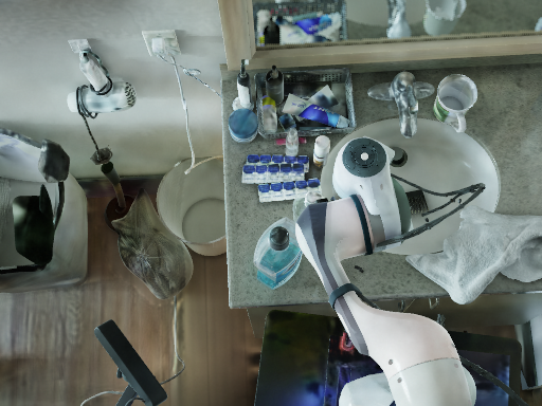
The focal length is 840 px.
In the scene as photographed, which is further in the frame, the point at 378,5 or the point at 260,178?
the point at 260,178

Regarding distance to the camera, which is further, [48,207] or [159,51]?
[48,207]

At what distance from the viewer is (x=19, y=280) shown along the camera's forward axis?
8.021ft

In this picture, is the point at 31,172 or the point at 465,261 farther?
the point at 31,172

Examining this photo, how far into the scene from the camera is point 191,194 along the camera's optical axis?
110.96 inches

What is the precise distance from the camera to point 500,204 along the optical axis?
195.3 centimetres

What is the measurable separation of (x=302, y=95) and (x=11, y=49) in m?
0.675

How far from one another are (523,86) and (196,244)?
42.08 inches

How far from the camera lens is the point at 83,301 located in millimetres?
2809

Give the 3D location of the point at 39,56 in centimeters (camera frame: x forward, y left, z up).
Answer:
(190.3, 52.4, 33.2)

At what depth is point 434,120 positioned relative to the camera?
2.030 metres

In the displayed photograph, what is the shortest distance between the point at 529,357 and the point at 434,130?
0.925 meters

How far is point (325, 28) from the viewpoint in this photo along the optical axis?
6.023 ft

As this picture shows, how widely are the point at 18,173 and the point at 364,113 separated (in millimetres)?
1130

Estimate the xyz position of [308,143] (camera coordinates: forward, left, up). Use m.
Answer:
(2.006, -0.090, 0.143)

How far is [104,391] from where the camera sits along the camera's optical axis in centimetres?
272.4

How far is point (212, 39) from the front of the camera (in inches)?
73.51

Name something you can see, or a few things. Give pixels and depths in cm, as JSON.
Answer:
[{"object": "hair dryer", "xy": [113, 95], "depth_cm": 200.5}, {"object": "bag", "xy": [166, 269], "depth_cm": 264.3}, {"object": "white cloth", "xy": [458, 268], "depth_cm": 187.1}, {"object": "dark bottle", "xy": [275, 85], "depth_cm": 191.8}, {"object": "grey basket", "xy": [343, 96], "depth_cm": 203.5}]
